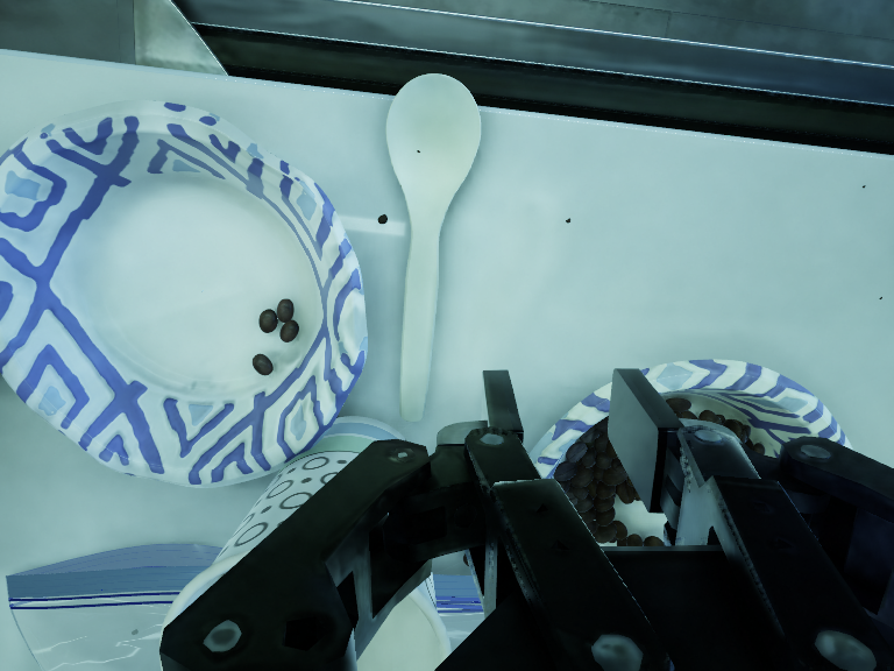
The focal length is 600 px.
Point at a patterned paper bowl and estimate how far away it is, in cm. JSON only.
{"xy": [121, 285], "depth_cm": 26.1}
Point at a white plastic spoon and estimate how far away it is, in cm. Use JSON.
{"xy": [441, 143], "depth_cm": 24.2}
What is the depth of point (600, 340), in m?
0.271
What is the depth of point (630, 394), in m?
0.149
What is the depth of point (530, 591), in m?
0.079
